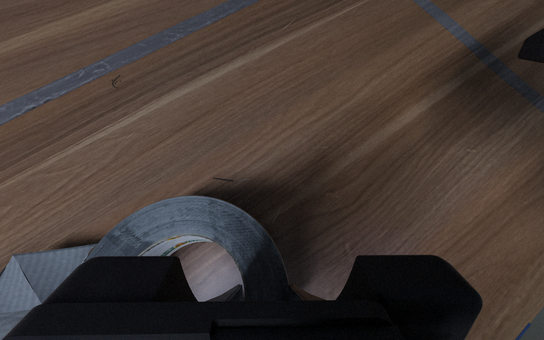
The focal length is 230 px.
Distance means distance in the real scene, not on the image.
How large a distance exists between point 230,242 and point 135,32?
0.967 feet

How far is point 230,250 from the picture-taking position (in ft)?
0.491

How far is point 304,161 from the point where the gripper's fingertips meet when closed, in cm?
13.7

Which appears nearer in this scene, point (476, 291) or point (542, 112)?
point (476, 291)

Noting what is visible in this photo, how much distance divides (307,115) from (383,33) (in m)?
0.172

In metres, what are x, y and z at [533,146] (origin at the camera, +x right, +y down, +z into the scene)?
(0.307, -0.028, 0.269)

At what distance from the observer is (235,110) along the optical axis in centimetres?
26.1

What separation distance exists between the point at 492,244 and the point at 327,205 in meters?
0.171

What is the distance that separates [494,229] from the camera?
0.773ft

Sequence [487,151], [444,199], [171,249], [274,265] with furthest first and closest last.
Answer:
[487,151]
[444,199]
[171,249]
[274,265]

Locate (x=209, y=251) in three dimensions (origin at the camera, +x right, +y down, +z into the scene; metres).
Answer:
(-0.058, 0.076, 0.213)

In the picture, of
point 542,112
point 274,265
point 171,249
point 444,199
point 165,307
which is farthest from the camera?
point 542,112

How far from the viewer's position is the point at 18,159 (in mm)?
229

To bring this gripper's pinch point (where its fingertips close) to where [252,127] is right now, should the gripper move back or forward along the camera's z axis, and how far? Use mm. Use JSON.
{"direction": "forward", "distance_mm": 107}

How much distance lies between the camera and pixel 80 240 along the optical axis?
0.209 metres

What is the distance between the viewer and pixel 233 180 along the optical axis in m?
0.235

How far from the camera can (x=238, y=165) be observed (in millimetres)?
241

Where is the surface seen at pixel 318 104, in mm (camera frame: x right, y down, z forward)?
(55, -77, 270)

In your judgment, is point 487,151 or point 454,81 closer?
point 487,151

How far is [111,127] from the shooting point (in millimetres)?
245

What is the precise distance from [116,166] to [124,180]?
17 mm

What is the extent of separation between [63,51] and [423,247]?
0.453 metres

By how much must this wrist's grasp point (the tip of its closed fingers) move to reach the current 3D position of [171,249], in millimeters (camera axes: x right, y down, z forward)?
(-75, -14, 34)

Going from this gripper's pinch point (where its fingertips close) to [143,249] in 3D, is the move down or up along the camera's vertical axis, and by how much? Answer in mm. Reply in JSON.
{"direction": "up", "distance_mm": 26}

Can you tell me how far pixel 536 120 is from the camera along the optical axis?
28.1cm

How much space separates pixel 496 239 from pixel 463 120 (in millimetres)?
137

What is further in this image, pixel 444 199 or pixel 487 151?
pixel 487 151
